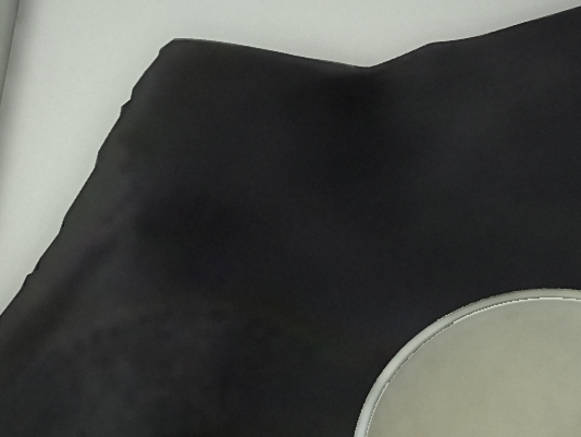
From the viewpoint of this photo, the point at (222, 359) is 816 mm away.
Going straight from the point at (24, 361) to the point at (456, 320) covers 188 mm.
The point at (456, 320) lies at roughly 680 mm from the camera.
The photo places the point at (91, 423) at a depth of 815 mm.
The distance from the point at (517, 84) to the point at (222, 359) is 129 mm.
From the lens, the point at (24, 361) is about 825 mm away.
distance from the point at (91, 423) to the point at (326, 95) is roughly 127 mm
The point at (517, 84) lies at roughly 860 mm from the camera.
